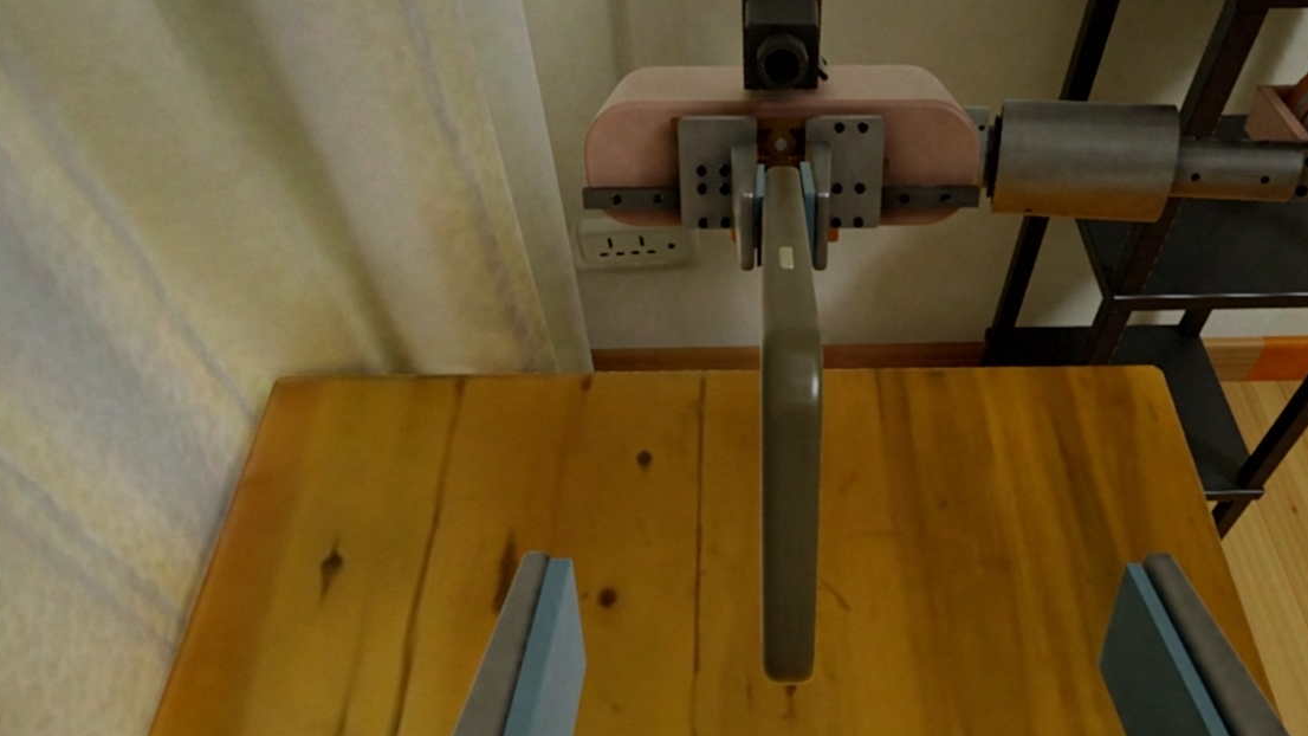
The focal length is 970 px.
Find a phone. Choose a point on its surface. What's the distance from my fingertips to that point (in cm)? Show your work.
Where the fingertips would meet: at (843, 612), depth ~ 14.4 cm
Phone: at (790, 546), depth ~ 18.4 cm
Ahead = object depth - fingertip depth = 18.4 - 14.4 = 4.0 cm
Right of the fingertips ~ -0.6 cm
Down from the fingertips ~ -0.8 cm
Total distance = sqrt(ahead**2 + right**2 + down**2) = sqrt(4.0**2 + (-0.6)**2 + (-0.8)**2) = 4.1 cm
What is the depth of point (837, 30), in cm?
94.1
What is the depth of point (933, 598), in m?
0.528
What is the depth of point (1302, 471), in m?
1.274
